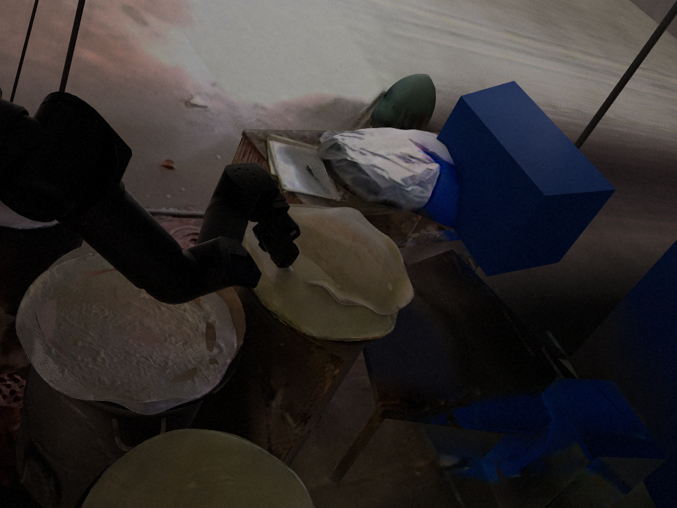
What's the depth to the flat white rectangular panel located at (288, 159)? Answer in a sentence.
In this image, the depth of the flat white rectangular panel located at (288, 159) is roughly 233 centimetres.
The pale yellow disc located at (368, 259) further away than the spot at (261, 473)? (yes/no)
Yes
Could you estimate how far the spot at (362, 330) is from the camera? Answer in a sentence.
The camera's distance to the spot at (362, 330) comes out to 165 centimetres.
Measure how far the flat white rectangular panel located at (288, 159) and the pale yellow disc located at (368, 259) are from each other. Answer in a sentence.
From the flat white rectangular panel located at (288, 159) to the pale yellow disc located at (368, 259) it is 66 centimetres.
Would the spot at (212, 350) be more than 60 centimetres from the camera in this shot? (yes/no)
Yes
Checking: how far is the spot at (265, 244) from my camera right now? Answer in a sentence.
The camera is separated from the spot at (265, 244) by 150 centimetres.
